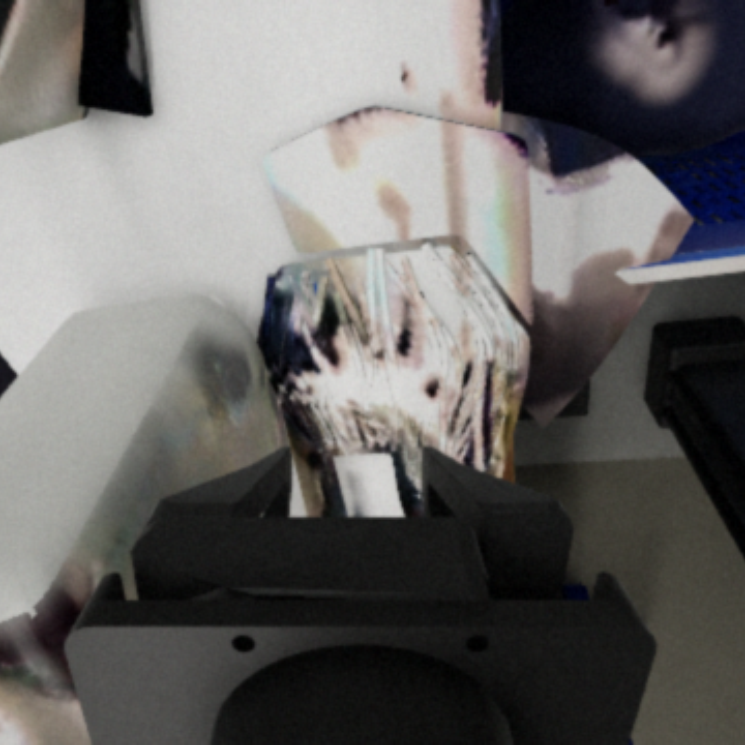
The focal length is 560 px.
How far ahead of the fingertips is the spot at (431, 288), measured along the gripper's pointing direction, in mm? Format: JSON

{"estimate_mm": 114}

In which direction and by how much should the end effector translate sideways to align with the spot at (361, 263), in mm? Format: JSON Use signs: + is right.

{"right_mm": 3}

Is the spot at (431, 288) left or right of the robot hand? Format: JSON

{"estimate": "right"}

